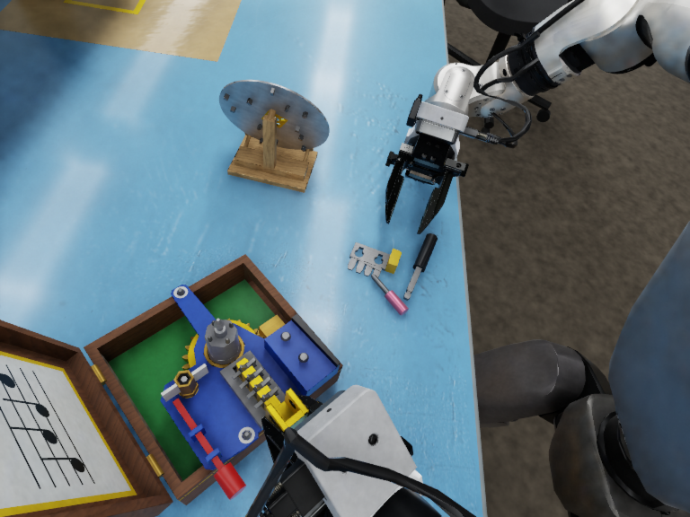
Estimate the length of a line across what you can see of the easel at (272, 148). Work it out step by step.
Real size ~ 9.6 cm
Opposite edges: (243, 139), (314, 163)
Apparent size = sqrt((314 - 243)**2 + (163 - 139)**2) = 75 px
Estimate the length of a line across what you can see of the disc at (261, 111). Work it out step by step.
Real size ~ 13.1 cm
Opposite edges: (219, 101), (329, 129)
Apparent size = sqrt((329 - 219)**2 + (129 - 101)**2) = 114 px
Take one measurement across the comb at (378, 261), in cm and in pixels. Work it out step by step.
Real size ~ 5.7 cm
Opposite edges: (349, 257), (397, 265)
Apparent size = sqrt((397 - 349)**2 + (265 - 257)**2) = 49 px
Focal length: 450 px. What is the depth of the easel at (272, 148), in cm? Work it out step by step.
Distance = focal length * real size / apparent size = 450 * 9.6 / 75 = 57.6 cm
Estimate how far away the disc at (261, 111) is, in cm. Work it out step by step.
Distance = focal length * real size / apparent size = 450 * 13.1 / 114 = 51.7 cm
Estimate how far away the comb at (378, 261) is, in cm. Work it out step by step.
Distance = focal length * real size / apparent size = 450 * 5.7 / 49 = 52.3 cm
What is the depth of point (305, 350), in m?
0.38
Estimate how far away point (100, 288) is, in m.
0.45
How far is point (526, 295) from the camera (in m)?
1.49
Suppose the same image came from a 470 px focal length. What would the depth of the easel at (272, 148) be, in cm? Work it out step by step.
Distance = focal length * real size / apparent size = 470 * 9.6 / 75 = 60.2 cm
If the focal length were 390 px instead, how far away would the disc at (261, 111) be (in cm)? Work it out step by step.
Distance = focal length * real size / apparent size = 390 * 13.1 / 114 = 44.8 cm
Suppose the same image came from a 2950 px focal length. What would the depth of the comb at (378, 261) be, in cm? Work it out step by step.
Distance = focal length * real size / apparent size = 2950 * 5.7 / 49 = 343.2 cm
